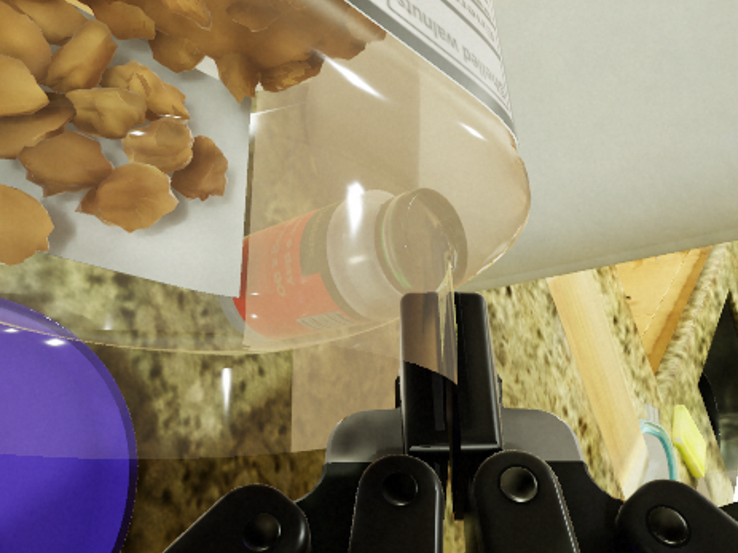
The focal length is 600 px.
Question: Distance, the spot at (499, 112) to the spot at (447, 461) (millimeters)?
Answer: 70 mm

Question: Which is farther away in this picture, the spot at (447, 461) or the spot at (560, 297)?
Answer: the spot at (560, 297)

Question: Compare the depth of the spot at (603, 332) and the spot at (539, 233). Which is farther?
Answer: the spot at (603, 332)

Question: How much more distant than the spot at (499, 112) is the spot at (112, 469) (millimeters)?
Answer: 93 mm

